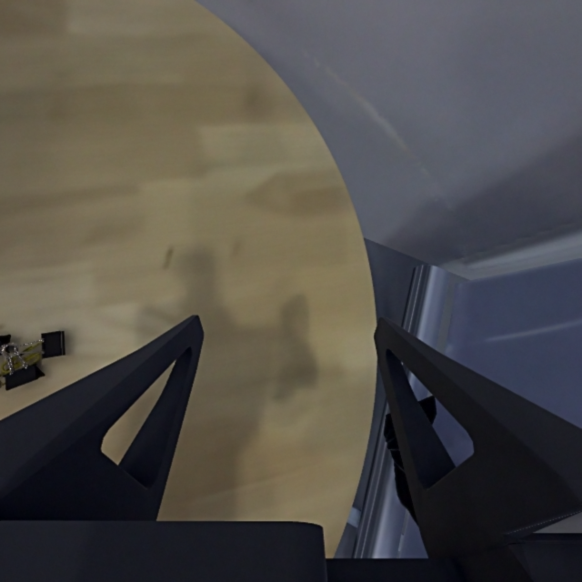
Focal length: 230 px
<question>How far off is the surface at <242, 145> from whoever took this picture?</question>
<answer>0.223 m</answer>
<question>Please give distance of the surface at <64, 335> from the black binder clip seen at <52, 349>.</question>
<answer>0.012 m</answer>
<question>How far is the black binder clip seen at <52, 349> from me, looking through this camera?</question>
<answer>0.175 m</answer>
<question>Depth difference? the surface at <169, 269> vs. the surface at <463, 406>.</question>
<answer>0.140 m</answer>
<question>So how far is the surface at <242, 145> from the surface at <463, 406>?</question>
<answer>0.253 m</answer>
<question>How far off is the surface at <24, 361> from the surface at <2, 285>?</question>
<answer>0.065 m</answer>
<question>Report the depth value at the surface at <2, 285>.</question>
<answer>0.184 m</answer>
